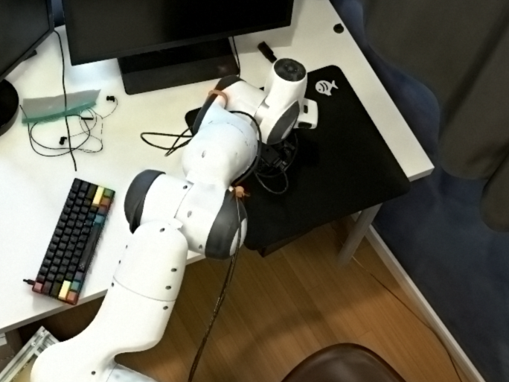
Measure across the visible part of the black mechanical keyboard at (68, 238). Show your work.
Real span ≈ 28.6 cm
Endpoints: (48, 296), (88, 182)
Apparent span = √((88 − 48)² + (296 − 182)²) = 121 px
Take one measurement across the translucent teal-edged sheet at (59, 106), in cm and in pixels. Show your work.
Real span ≈ 18.5 cm
Endpoints: (22, 111), (95, 102)
Apparent span = √((95 − 22)² + (111 − 102)²) = 74 px
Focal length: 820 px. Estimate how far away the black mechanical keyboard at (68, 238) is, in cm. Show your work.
Distance = focal length × real span / apparent span = 820 × 28.6 / 121 = 193.8 cm
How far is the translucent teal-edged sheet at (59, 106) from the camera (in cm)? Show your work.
Distance = focal length × real span / apparent span = 820 × 18.5 / 74 = 205.0 cm
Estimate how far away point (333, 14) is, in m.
2.292
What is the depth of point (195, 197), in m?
1.371
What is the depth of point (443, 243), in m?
2.354
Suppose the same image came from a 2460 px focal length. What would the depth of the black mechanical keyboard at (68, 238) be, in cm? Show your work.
Distance = focal length × real span / apparent span = 2460 × 28.6 / 121 = 581.5 cm
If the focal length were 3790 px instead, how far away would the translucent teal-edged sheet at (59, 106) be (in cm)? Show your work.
Distance = focal length × real span / apparent span = 3790 × 18.5 / 74 = 947.5 cm
